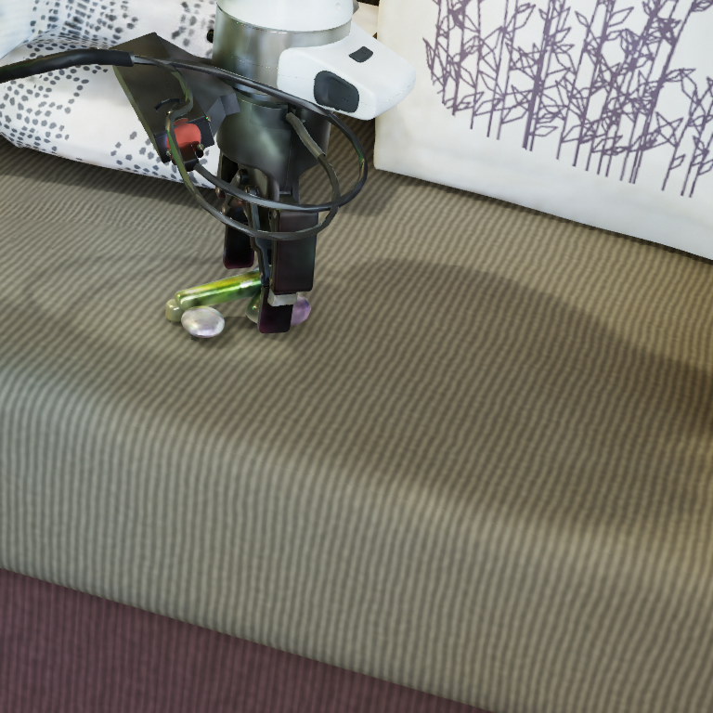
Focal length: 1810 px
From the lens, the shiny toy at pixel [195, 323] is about 1.3 m away.
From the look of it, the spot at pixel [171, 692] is 1.3 m from the camera.
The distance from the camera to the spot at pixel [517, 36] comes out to 1.5 m.
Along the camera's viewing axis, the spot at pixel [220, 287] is 1.3 m out.
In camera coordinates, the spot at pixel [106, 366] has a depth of 1.2 m.
